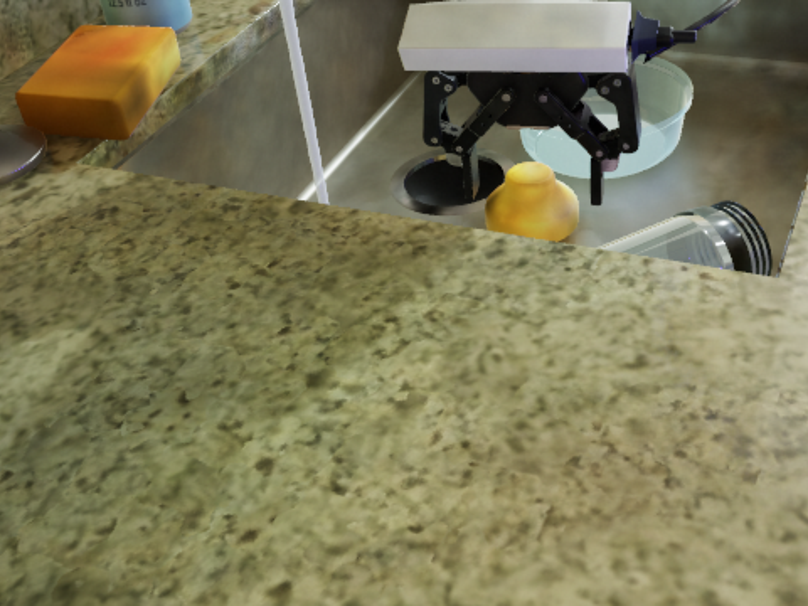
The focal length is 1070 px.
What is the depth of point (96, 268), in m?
0.529
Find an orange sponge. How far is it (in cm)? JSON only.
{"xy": [56, 100], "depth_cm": 62.8}
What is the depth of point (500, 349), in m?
0.450
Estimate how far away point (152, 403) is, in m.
0.445
